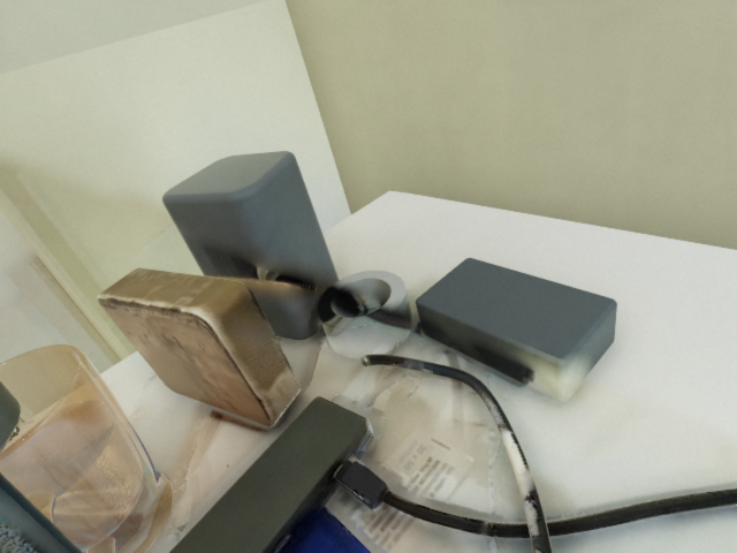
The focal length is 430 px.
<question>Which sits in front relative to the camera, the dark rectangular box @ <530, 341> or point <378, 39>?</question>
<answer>The dark rectangular box @ <530, 341>.</answer>
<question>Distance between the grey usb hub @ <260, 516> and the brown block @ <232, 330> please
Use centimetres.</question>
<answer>6.8 cm.</answer>
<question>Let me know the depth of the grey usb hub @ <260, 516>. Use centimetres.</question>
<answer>15.0 cm.</answer>
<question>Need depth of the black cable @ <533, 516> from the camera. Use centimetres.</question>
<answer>12.0 cm.</answer>
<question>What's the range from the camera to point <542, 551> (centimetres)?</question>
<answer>11.3 cm.</answer>
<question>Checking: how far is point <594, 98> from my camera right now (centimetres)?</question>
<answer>24.0 cm.</answer>
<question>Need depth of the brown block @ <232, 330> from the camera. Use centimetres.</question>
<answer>16.9 cm.</answer>
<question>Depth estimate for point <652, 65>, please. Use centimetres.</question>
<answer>21.4 cm.</answer>
